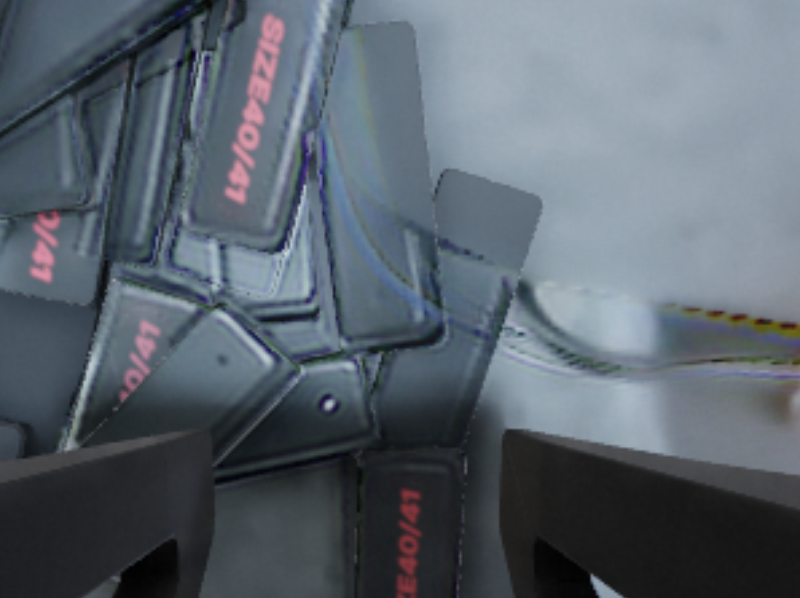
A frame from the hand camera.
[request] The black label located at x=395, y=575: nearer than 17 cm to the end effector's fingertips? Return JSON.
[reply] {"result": true}
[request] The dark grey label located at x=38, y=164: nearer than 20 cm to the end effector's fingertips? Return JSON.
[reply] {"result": true}
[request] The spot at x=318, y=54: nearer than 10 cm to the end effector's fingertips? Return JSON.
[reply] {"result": true}
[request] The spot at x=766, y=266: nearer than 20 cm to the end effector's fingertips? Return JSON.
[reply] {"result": true}
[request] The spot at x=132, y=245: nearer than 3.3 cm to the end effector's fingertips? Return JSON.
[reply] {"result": false}
